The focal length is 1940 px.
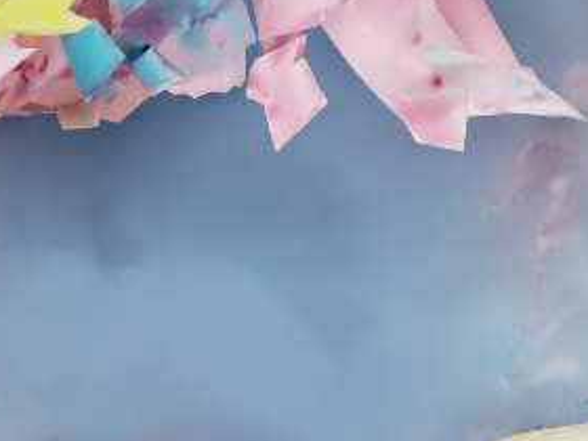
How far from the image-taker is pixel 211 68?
88.3 centimetres

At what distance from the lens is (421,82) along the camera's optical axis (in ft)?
2.81

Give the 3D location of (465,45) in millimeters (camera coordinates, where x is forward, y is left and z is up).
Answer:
(913, -81, 83)

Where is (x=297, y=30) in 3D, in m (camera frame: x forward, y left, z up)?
(0.827, -0.001, 0.081)

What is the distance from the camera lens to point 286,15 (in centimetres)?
82.5

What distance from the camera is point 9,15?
827mm

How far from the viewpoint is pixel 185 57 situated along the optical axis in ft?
2.87

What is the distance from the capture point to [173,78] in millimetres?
823

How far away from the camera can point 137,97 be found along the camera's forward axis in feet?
2.93

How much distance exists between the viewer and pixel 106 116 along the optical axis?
2.927 feet

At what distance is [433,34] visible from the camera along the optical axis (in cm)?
92.1
